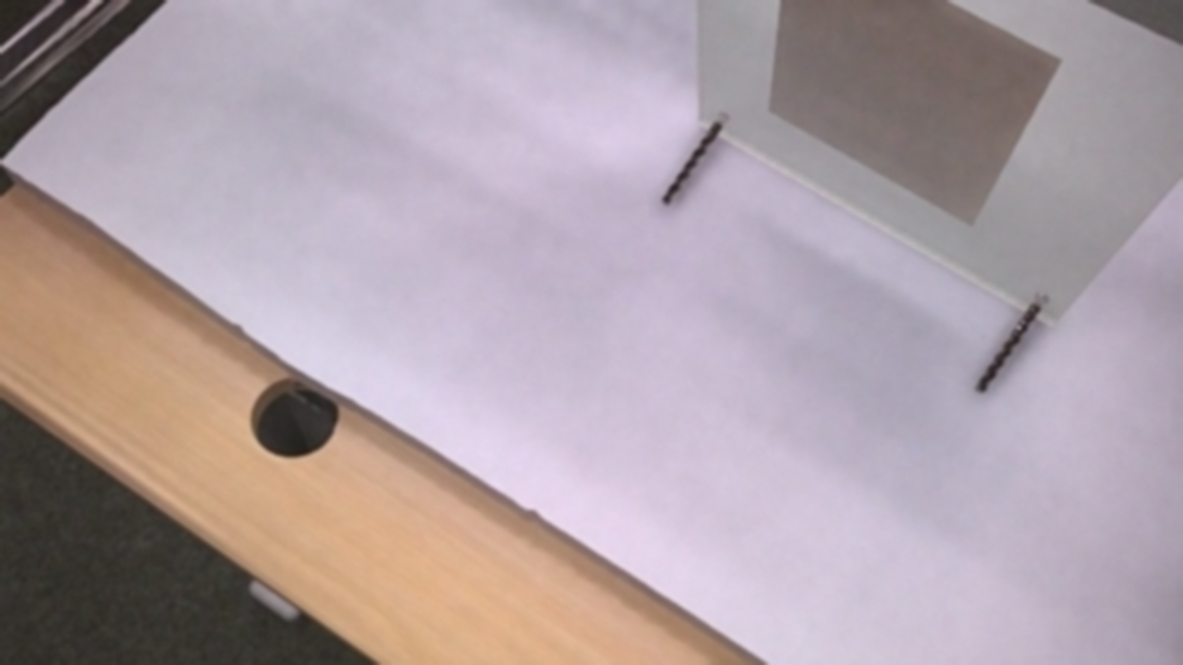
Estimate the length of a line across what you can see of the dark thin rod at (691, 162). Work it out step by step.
True size ≈ 6.2 cm
Edges: (663, 204), (719, 123)
Apparent size = √((719 - 663)² + (204 - 123)²) = 98 px
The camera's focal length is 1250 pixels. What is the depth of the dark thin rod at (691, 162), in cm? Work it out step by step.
Depth = focal length × true size / apparent size = 1250 × 6.2 / 98 = 79.1 cm
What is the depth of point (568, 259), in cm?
73.3
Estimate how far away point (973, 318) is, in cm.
72.1
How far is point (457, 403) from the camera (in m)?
0.690
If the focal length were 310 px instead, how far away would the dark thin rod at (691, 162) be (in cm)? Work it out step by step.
Depth = focal length × true size / apparent size = 310 × 6.2 / 98 = 19.6 cm
